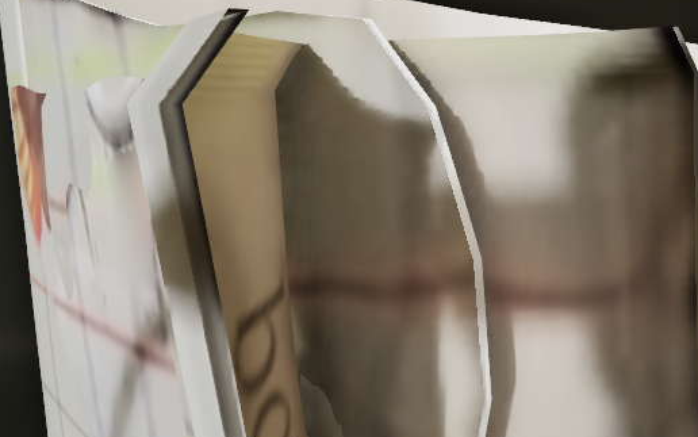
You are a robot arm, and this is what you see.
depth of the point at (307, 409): 8.6cm.
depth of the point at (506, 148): 7.9cm.
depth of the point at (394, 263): 7.4cm.
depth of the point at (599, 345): 8.4cm.
